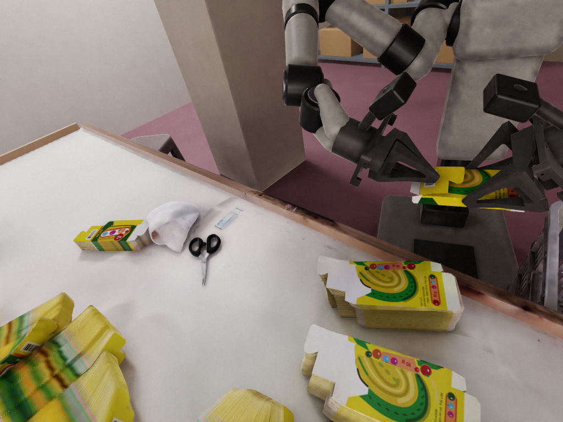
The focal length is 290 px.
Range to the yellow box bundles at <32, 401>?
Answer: 39.3cm
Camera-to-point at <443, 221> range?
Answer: 112.7cm
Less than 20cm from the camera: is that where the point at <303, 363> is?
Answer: no
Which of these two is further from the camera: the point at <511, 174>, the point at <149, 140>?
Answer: the point at <149, 140>
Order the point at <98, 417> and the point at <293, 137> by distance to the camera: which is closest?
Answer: the point at <98, 417>
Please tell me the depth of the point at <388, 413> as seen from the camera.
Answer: 29.6cm
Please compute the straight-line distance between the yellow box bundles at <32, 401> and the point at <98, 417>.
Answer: 11.3cm
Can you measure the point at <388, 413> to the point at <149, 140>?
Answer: 166.7cm
